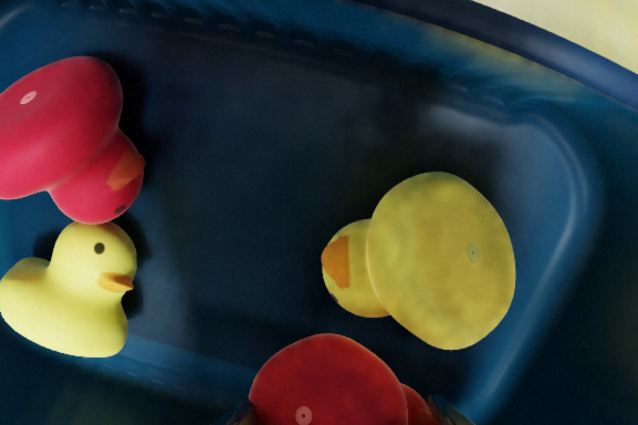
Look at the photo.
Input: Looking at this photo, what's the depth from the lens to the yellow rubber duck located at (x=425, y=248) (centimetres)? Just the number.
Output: 10.1
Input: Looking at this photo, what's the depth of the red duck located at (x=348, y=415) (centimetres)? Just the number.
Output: 10.8
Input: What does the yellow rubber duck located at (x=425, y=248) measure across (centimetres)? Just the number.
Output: 4.3
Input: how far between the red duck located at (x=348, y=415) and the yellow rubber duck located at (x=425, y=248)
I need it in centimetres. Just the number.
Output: 4.3
